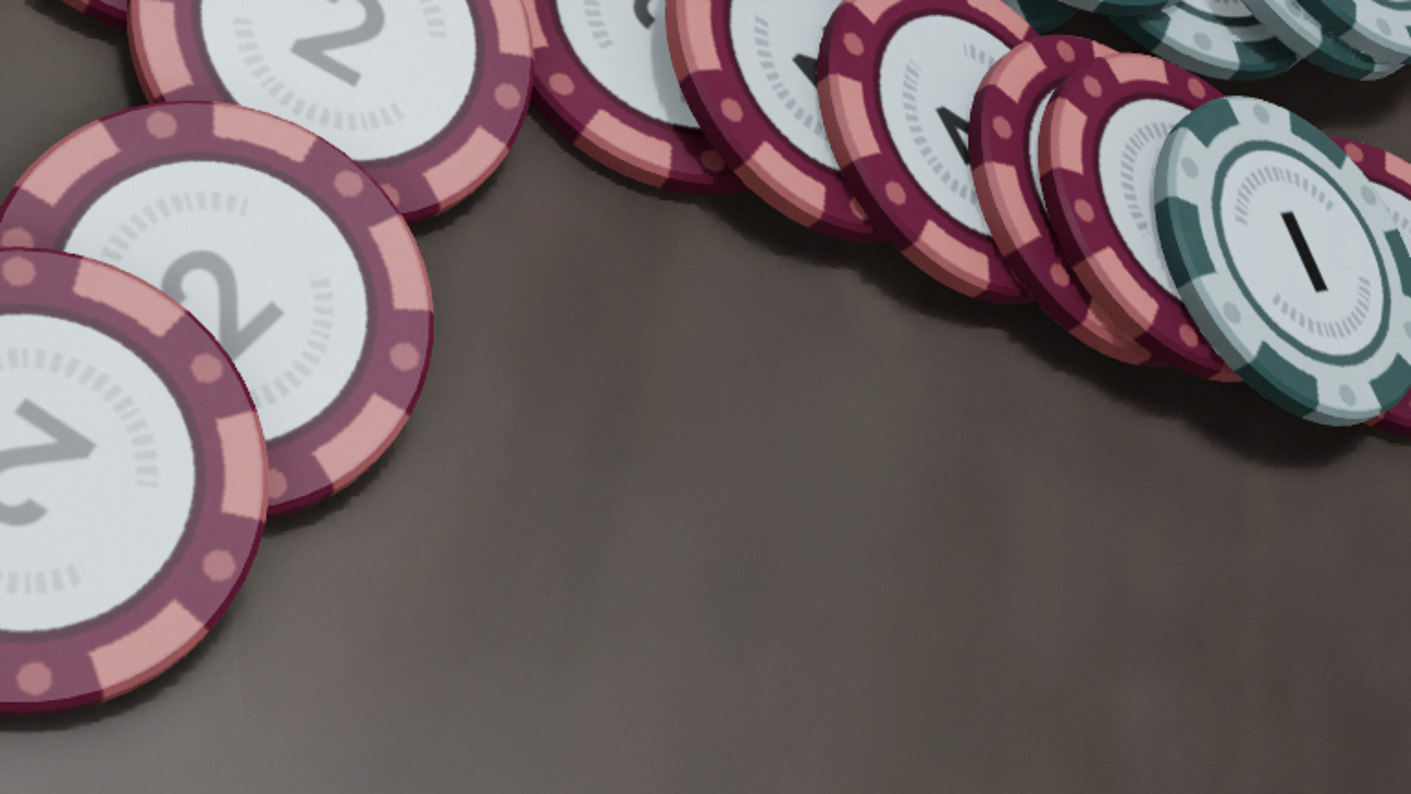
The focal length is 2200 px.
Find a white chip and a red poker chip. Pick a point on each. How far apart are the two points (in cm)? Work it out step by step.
White chip: pixel (1292, 274), depth: about 24.2 cm
Red poker chip: pixel (1121, 96), depth: about 24.4 cm
Offset across the image: about 2.7 cm
Depth offset = 24.4 - 24.2 = 0.2 cm
Total distance = sqrt(offset across the image^2 + depth offset^2) = sqrt(2.7^2 + 0.2^2) = 2.7 cm
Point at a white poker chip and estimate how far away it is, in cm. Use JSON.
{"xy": [1283, 11], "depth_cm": 25.9}
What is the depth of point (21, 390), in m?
0.181
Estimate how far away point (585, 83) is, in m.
0.225
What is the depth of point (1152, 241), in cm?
23.6
